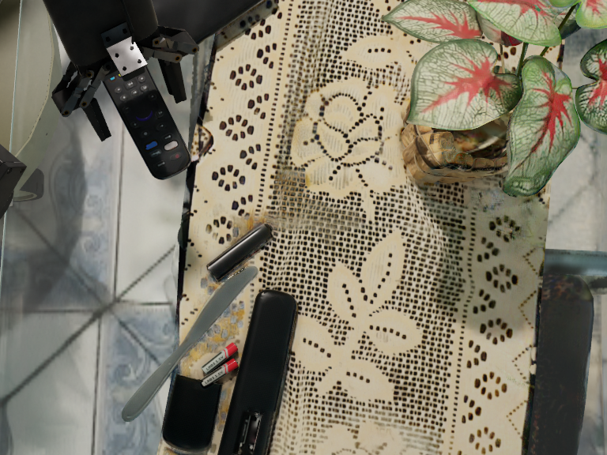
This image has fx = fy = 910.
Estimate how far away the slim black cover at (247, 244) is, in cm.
98.2
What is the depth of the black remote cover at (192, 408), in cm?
94.8
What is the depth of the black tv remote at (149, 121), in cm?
98.9
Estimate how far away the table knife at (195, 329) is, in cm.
96.1
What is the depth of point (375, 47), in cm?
101.9
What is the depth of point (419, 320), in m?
0.98
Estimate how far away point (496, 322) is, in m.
0.98
